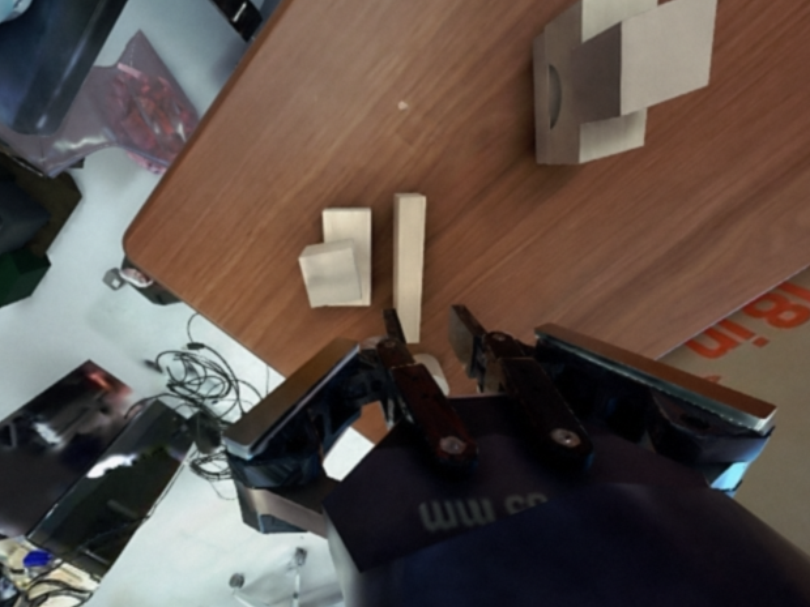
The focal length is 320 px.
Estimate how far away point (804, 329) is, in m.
0.221
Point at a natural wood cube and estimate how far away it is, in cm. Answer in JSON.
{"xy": [672, 65], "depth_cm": 11.3}
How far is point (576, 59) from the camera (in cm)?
13.1
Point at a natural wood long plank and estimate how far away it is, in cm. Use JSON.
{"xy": [409, 298], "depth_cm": 19.7}
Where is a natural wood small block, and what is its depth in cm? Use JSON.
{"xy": [323, 270], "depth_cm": 17.3}
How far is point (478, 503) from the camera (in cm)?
6.5
